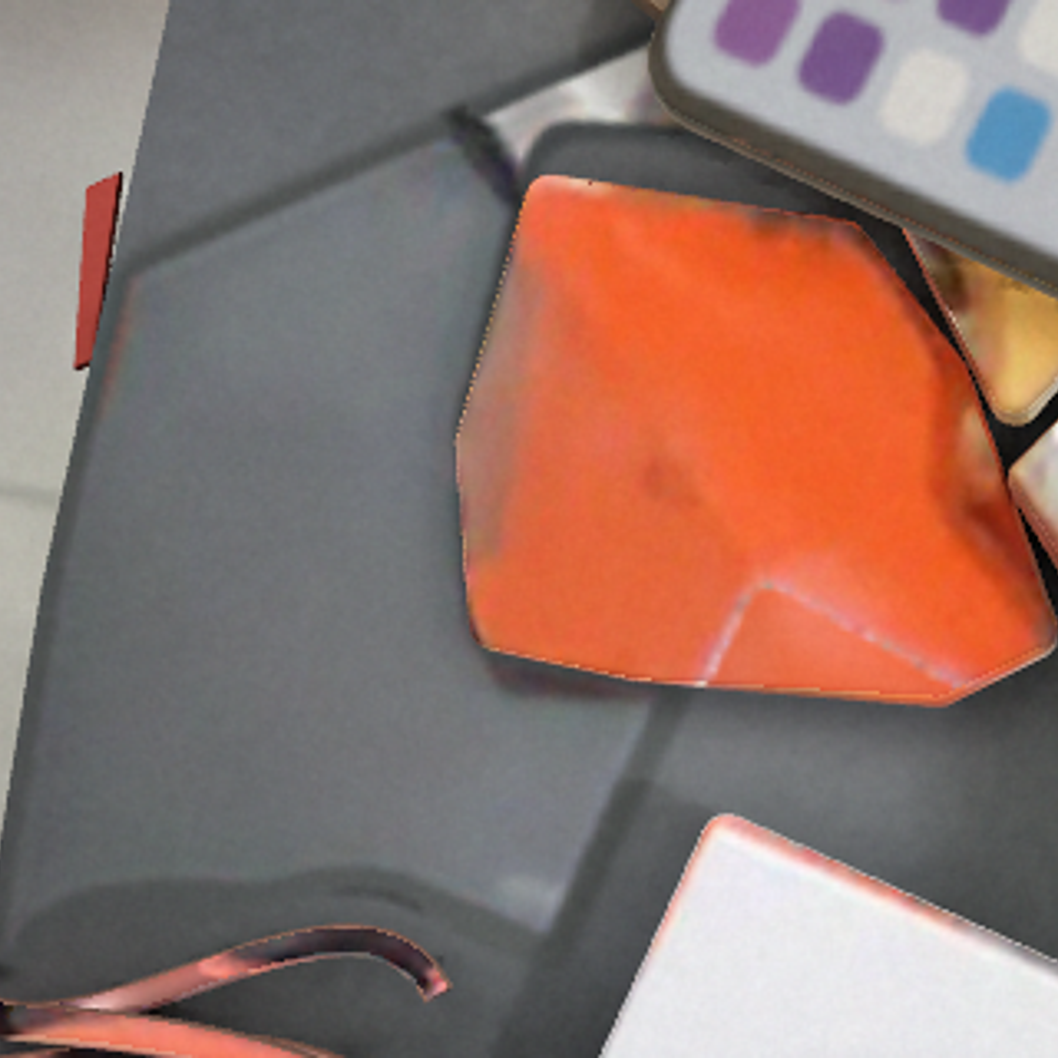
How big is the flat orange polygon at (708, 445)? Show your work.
Real size ≈ 8.6 cm
Edges: (466, 408), (1011, 492)
Apparent size = √((1011 − 466)² + (492 − 408)²) = 551 px
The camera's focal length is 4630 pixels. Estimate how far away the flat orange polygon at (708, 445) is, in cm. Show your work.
Distance from the camera = focal length × real size ÷ apparent size = 4630 × 8.6 ÷ 551 = 72.3 cm
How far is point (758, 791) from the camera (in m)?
0.712
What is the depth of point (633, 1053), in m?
0.664
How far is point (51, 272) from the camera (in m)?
1.481
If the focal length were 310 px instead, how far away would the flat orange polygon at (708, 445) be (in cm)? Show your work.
Distance from the camera = focal length × real size ÷ apparent size = 310 × 8.6 ÷ 551 = 4.8 cm
